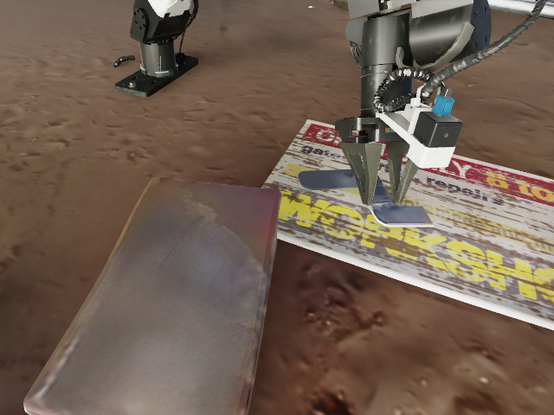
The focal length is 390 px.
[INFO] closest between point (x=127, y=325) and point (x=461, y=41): Point (x=127, y=325).
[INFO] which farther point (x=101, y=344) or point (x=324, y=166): Point (x=324, y=166).
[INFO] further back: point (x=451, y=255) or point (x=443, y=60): Point (x=451, y=255).
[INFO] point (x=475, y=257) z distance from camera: 445 mm.
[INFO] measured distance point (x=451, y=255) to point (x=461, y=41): 225 mm.
